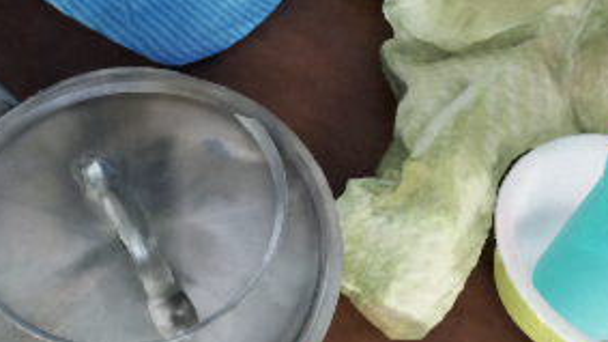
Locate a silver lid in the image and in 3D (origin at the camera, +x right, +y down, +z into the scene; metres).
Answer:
[119, 183], at (-0.074, 0.005, 0.261)

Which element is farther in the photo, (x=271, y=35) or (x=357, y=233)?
(x=271, y=35)

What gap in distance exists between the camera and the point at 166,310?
0.277 metres

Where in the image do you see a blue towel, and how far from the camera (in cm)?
(190, 9), 48.5 cm

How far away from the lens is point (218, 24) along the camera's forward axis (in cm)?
47.9

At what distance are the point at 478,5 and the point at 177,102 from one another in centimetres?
23.5

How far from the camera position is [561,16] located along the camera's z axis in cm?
44.5

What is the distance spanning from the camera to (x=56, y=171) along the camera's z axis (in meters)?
0.309

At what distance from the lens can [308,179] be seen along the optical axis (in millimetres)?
323

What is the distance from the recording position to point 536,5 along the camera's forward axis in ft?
1.515

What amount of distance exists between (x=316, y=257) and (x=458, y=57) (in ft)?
0.664

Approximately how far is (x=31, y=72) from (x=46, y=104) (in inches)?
5.21

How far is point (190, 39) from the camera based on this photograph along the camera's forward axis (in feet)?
1.541

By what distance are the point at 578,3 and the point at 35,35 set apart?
36.5 cm

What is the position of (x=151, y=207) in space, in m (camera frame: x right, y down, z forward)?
(-0.071, 0.017, 0.301)

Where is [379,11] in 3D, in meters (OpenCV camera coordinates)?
(0.053, -0.113, 0.500)

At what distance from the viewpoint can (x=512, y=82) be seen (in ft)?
1.337
